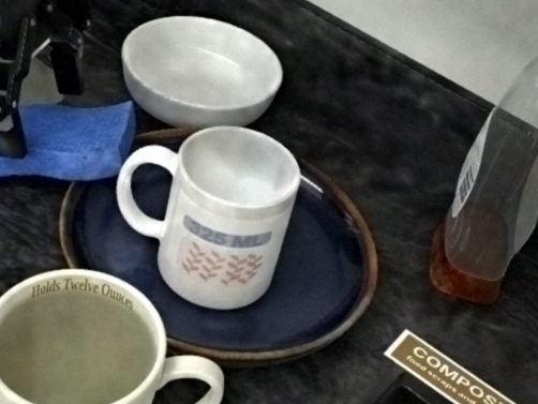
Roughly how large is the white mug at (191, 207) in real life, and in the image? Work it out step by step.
Physical size ≈ 11.9 cm
Edges: (116, 186), (284, 235)
Apparent size = √((284 − 116)² + (235 − 186)²) = 175 px
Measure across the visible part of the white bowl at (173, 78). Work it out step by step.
Physical size ≈ 13.8 cm
Edges: (123, 72), (282, 72)
Apparent size = 282 − 123 = 159 px
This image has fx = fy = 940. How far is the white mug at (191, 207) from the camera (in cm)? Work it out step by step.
Depth = focal length × physical size / apparent size = 940 × 11.9 / 175 = 63.9 cm
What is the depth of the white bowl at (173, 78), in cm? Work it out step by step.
Depth = focal length × physical size / apparent size = 940 × 13.8 / 159 = 81.6 cm
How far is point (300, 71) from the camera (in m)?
0.83
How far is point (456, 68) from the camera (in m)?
0.74
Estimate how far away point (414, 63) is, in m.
0.76
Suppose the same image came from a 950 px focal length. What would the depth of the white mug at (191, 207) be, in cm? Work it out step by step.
Depth = focal length × physical size / apparent size = 950 × 11.9 / 175 = 64.6 cm
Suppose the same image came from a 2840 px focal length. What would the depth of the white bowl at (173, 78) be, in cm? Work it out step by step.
Depth = focal length × physical size / apparent size = 2840 × 13.8 / 159 = 246.5 cm
